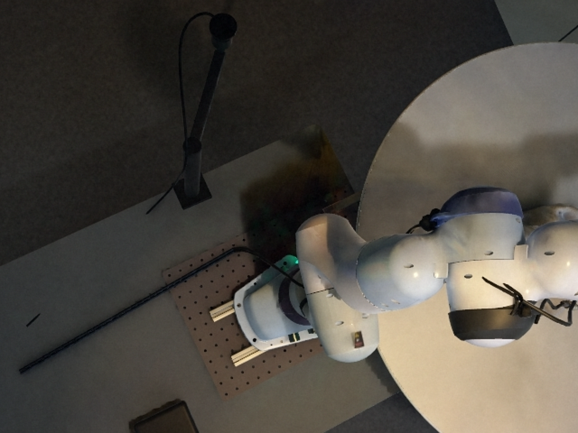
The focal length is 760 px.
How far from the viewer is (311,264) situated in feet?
4.080

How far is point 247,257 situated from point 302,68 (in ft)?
3.989

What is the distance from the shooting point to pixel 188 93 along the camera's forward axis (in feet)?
8.599

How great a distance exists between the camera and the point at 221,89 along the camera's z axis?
2.638 m

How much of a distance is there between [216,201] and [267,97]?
1060mm

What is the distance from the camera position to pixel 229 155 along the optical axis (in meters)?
2.604

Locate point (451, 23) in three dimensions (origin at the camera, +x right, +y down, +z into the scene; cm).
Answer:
(59.6, -71.0, 278.3)

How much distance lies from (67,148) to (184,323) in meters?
1.153

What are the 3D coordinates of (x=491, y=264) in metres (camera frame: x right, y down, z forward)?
(0.263, 0.063, 0.980)

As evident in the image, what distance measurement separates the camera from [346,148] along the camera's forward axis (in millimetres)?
2659

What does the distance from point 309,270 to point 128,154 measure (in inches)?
57.39

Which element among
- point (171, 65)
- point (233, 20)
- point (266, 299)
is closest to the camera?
point (233, 20)

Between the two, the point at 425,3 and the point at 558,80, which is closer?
the point at 558,80

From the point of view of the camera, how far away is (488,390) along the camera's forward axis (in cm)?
147.3

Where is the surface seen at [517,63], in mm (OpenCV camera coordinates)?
(480, -322, 1594)

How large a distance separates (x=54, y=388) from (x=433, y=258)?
36.29 inches

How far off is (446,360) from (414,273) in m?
0.520

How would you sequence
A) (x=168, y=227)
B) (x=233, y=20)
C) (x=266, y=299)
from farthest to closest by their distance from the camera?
(x=168, y=227) → (x=266, y=299) → (x=233, y=20)

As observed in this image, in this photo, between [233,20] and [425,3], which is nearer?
[233,20]

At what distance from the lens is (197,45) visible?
2.652 metres

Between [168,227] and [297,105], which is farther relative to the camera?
[297,105]

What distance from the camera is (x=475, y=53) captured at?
2776 millimetres

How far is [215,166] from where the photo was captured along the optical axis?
8.503 ft
